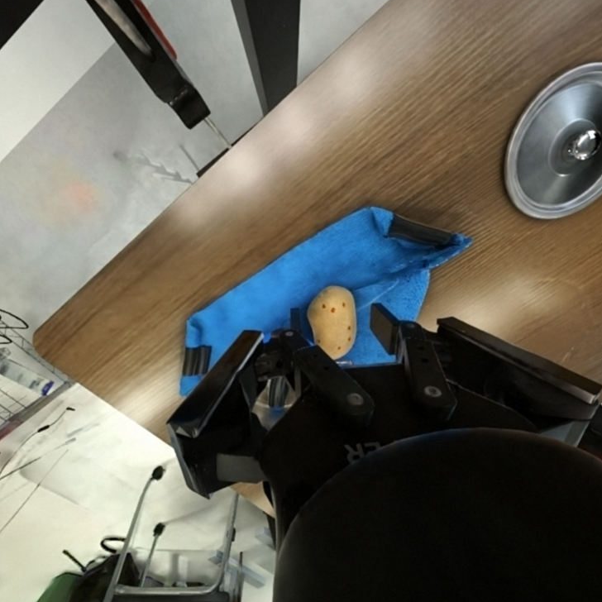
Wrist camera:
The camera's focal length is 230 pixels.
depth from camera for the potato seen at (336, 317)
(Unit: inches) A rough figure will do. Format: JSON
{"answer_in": 6}

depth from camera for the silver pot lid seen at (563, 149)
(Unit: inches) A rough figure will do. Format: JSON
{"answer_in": 7}

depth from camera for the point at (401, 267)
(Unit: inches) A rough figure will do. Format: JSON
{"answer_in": 7}

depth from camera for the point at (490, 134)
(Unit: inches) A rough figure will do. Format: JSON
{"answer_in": 6}

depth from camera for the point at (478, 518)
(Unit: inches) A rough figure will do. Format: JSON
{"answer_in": 1}

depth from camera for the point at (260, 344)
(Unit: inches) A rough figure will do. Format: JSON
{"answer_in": 4}

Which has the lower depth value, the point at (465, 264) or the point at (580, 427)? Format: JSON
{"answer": "point at (580, 427)"}

